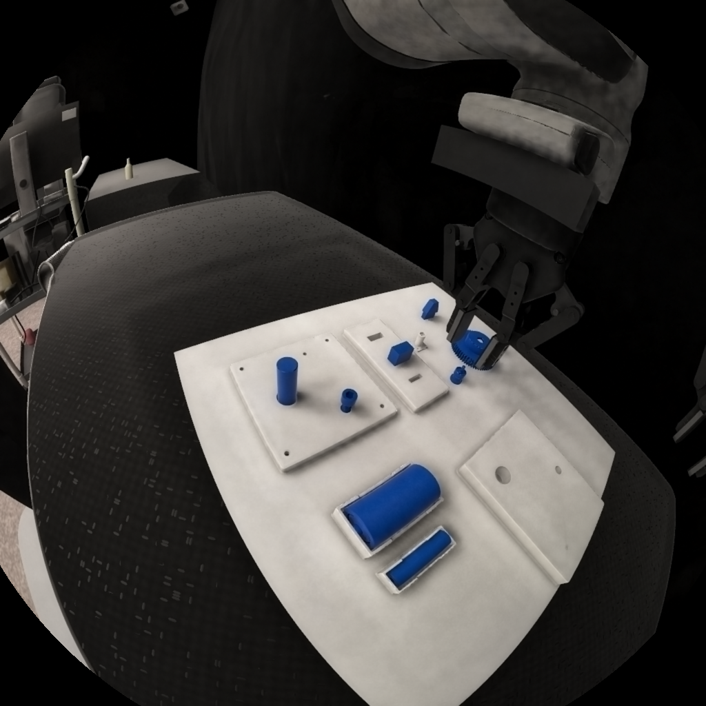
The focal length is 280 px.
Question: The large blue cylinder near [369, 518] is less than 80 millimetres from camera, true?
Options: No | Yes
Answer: No

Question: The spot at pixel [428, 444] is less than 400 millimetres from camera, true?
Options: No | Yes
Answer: Yes

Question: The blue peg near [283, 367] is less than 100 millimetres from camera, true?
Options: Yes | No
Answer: No

